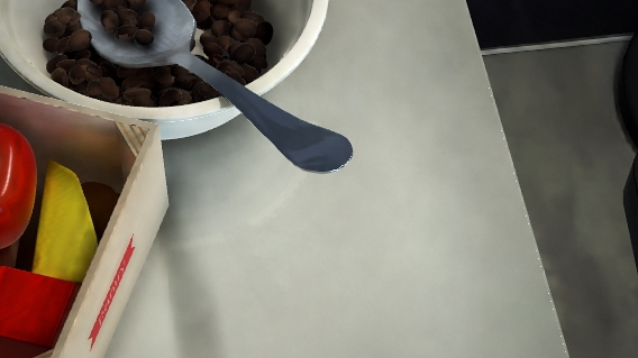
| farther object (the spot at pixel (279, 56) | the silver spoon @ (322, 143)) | spot at pixel (279, 56) |
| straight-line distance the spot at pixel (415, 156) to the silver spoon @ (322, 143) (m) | 0.113 |
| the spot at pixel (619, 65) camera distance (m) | 1.857 |
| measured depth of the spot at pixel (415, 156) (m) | 0.725 |
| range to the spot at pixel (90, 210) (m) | 0.676 |
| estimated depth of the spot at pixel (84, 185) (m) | 0.683 |
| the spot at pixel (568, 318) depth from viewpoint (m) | 1.661 |
